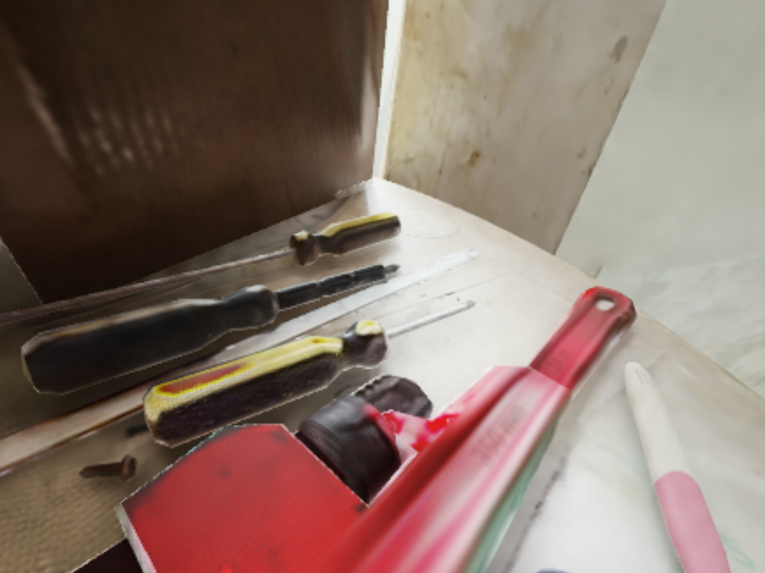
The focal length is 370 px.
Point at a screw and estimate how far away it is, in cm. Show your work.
Position in the image: (122, 468)
Edge pixels: (82, 468), (137, 468)
Span in pixels = 137 - 82 = 55 px
Actual span ~ 1.5 cm
Distance from the camera = focal length * actual span / span in pixels = 370 * 1.5 / 55 = 10.1 cm
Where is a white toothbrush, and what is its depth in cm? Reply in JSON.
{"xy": [692, 542], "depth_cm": 9.8}
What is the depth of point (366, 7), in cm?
26.9
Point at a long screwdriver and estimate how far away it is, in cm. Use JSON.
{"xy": [349, 231], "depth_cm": 23.0}
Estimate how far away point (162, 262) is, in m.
0.199
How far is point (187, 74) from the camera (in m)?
0.174
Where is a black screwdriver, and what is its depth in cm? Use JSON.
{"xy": [72, 348], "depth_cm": 11.9}
